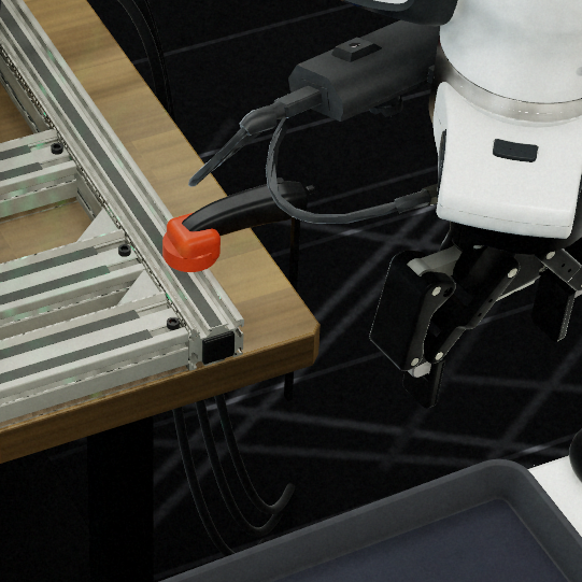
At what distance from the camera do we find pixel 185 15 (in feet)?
10.77

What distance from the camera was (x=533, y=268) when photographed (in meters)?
1.42

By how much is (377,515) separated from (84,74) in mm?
515

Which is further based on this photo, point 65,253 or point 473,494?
point 65,253

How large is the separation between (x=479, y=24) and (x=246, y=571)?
43.7cm

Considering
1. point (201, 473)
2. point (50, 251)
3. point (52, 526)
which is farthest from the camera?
point (201, 473)

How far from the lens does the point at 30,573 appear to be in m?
2.32

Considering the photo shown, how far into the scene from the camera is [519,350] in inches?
113.09

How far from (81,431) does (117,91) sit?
0.32 m

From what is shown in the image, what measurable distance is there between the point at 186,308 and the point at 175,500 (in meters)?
0.93

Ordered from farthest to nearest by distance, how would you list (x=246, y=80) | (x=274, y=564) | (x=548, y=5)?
1. (x=246, y=80)
2. (x=274, y=564)
3. (x=548, y=5)

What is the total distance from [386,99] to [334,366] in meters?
1.48

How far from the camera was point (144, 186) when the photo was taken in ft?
6.12

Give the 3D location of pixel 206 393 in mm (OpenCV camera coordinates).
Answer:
(-55, 66, 1798)

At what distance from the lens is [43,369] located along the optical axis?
1731 mm

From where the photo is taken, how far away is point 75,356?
68.54 inches

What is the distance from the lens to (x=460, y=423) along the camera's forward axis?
279.0 cm

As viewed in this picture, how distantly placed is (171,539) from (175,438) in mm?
136

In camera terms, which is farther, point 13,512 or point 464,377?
point 464,377

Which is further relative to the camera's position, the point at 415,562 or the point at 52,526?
the point at 52,526

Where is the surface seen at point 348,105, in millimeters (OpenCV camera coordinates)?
(28, -90, 1358)

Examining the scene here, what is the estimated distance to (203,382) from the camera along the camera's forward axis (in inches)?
70.51

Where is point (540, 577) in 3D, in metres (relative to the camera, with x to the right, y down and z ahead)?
(0.144, 0.165, 1.613)
